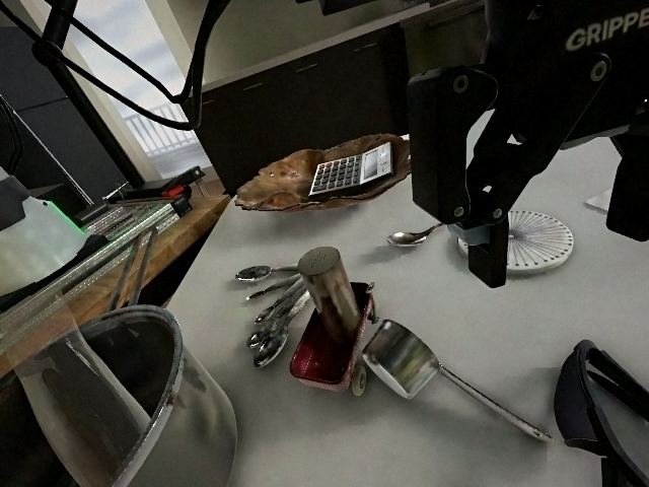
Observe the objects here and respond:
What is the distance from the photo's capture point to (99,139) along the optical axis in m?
0.667

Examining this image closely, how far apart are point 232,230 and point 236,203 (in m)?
0.062

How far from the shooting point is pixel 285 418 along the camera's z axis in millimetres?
243

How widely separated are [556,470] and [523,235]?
210mm

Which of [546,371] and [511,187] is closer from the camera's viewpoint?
[511,187]

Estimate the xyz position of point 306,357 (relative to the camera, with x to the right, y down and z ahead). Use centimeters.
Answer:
(-1.5, 9.4, 24.7)

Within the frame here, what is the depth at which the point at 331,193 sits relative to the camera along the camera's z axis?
0.482m

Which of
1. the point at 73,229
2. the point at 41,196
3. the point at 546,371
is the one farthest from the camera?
the point at 41,196

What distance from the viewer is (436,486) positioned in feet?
0.598

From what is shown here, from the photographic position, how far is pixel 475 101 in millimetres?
105

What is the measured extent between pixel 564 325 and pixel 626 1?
0.217m

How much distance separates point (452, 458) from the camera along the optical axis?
0.626 feet

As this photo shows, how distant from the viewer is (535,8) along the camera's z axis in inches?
3.95

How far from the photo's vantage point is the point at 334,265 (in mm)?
209

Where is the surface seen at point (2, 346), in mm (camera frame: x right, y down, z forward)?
(-446, 143, 414)

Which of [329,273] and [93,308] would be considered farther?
[93,308]

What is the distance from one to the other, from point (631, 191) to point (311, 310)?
0.266 meters
